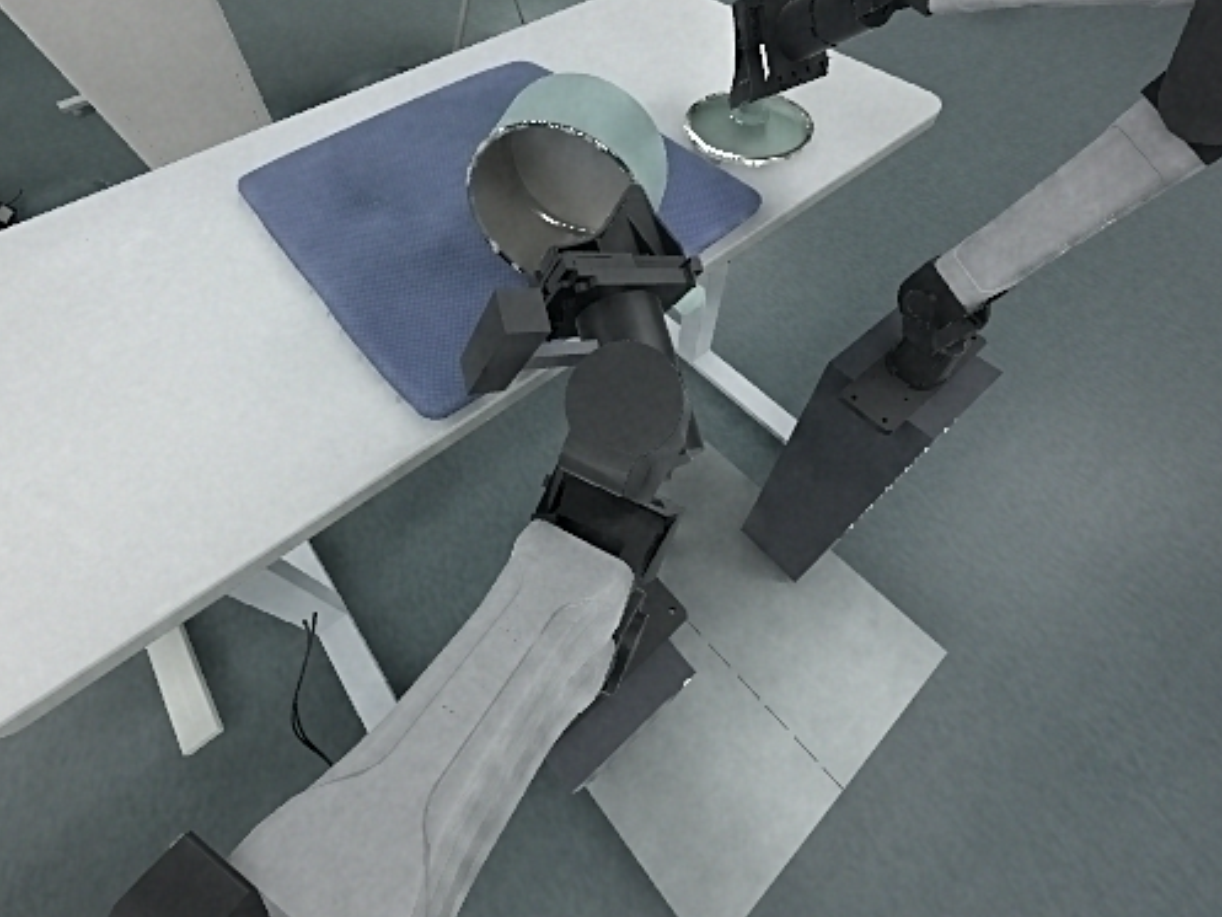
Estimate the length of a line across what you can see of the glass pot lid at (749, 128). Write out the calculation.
Actual size ≈ 16.6 cm
Opposite edges: (683, 125), (813, 132)
Size in the image = √((813 − 683)² + (132 − 125)²) = 130 px
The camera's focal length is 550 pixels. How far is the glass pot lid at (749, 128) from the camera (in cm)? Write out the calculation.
Distance from the camera = focal length × actual size ÷ size in the image = 550 × 16.6 ÷ 130 = 70.2 cm
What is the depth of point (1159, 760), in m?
0.959
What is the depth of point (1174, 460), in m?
1.267
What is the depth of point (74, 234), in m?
0.651
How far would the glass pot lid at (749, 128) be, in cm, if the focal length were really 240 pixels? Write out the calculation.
Distance from the camera = focal length × actual size ÷ size in the image = 240 × 16.6 ÷ 130 = 30.6 cm
